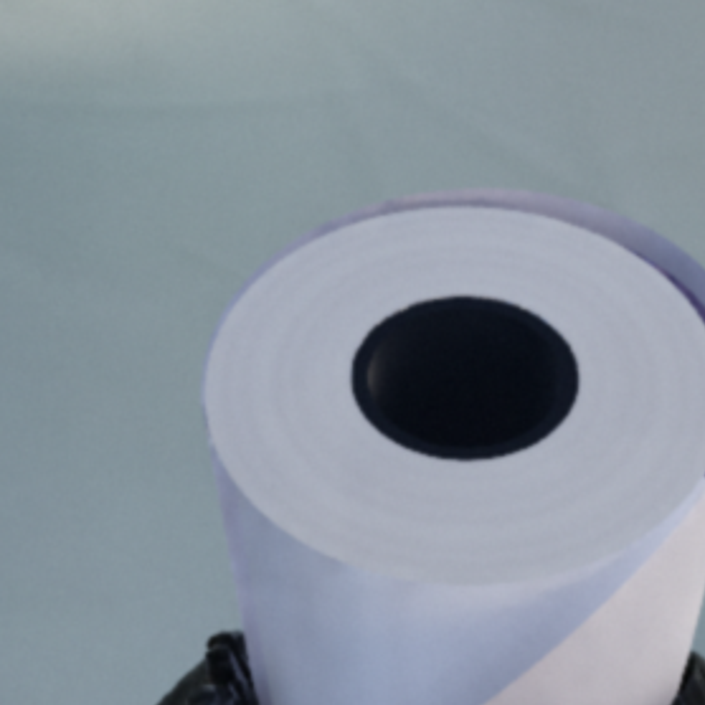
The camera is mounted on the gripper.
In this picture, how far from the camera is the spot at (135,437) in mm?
The camera is 255 millimeters from the spot at (135,437).
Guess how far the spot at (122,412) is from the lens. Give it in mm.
Roughly 258 millimeters from the viewpoint.
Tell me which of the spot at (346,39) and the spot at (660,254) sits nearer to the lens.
The spot at (660,254) is in front.
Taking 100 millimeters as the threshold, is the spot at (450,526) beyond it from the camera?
nope
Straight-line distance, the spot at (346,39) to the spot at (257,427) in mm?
approx 238 millimeters
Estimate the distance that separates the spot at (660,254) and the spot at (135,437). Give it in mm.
Somewhere around 186 millimeters.
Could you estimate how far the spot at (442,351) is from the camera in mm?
About 77 millimeters from the camera.
